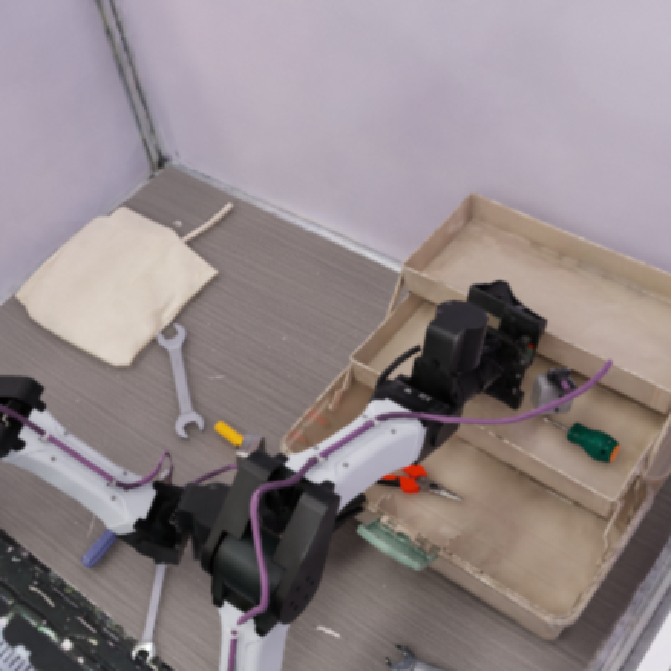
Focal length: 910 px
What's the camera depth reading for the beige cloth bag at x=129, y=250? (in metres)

1.61 m

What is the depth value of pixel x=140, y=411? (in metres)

1.39 m

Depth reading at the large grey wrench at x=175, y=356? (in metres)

1.44 m

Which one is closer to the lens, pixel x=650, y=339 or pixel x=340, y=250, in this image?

Pixel x=650, y=339

